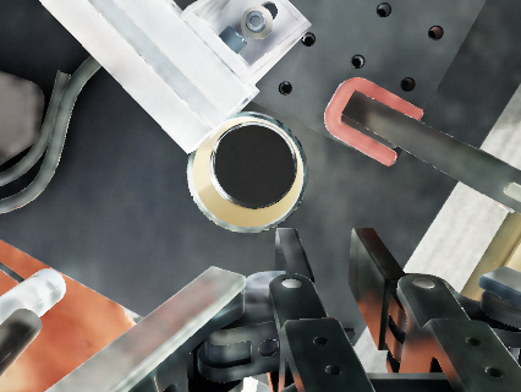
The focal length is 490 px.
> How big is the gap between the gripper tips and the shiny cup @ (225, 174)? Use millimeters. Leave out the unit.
103
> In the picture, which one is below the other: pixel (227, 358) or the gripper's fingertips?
Pixel (227, 358).
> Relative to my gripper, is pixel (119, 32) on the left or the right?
left
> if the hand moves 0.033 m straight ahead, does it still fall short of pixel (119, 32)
Yes.
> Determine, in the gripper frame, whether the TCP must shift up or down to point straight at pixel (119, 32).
up
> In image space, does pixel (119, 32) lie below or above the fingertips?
Above.
